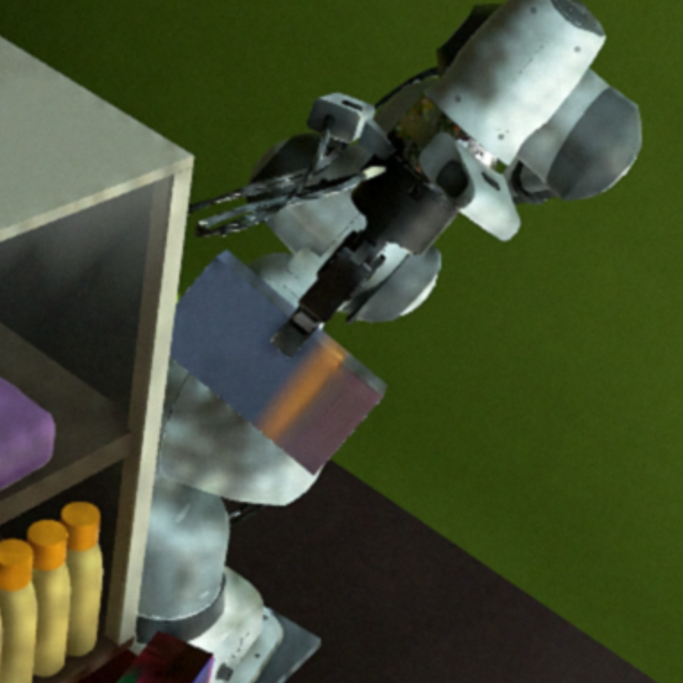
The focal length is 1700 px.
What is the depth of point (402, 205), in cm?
130.6
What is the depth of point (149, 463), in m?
1.180
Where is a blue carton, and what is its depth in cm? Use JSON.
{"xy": [298, 413], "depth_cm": 134.8}
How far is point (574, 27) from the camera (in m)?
1.286
